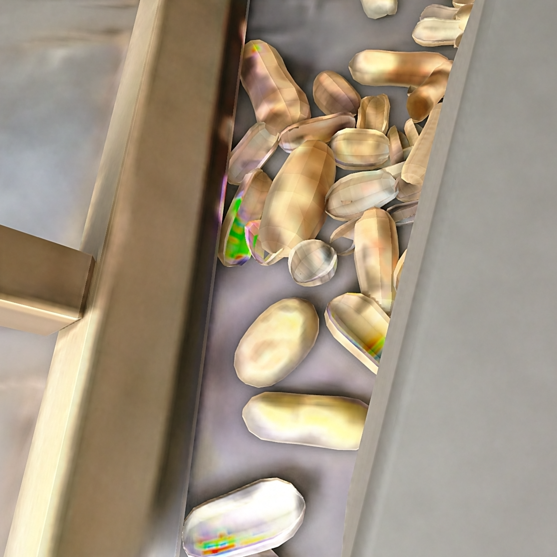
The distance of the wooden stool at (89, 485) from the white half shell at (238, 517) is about 5 centimetres.
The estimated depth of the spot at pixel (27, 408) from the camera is 17 centimetres.
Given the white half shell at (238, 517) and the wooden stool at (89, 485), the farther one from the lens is the white half shell.
